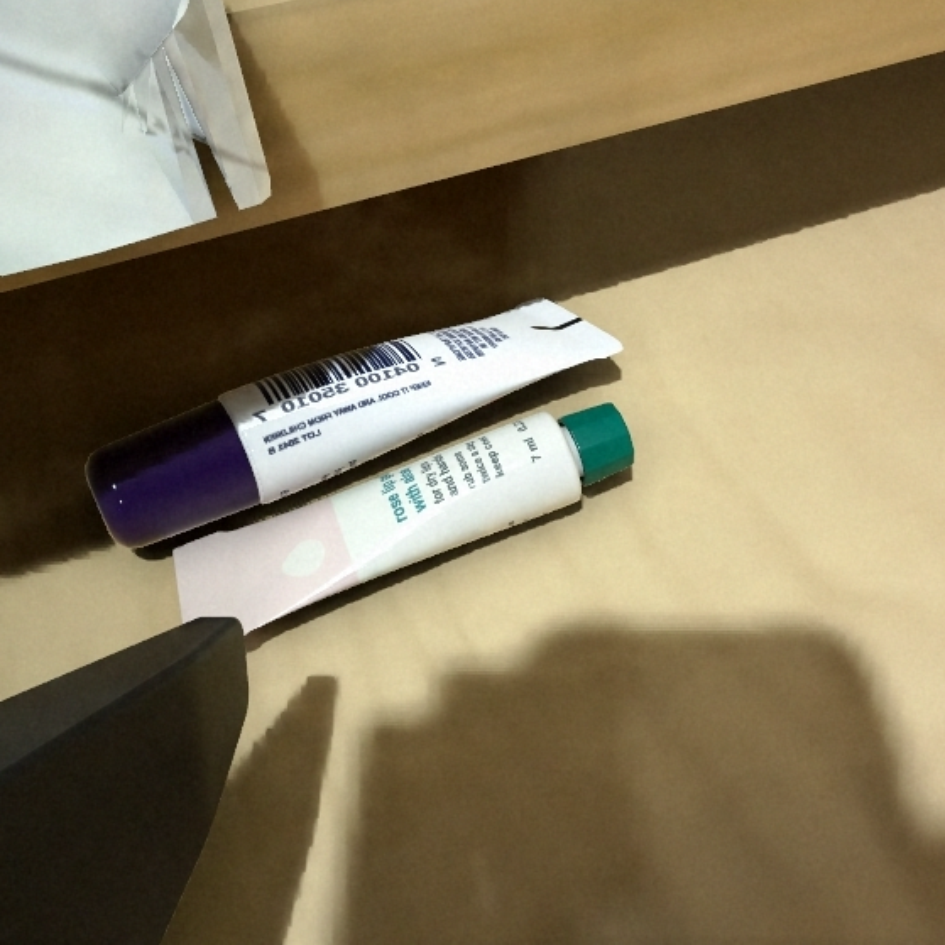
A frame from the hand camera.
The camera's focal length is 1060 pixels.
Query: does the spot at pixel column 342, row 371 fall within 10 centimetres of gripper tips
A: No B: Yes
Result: B
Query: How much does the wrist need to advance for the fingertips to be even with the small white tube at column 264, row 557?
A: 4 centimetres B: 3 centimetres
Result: A
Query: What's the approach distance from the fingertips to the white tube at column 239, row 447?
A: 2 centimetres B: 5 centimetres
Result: B
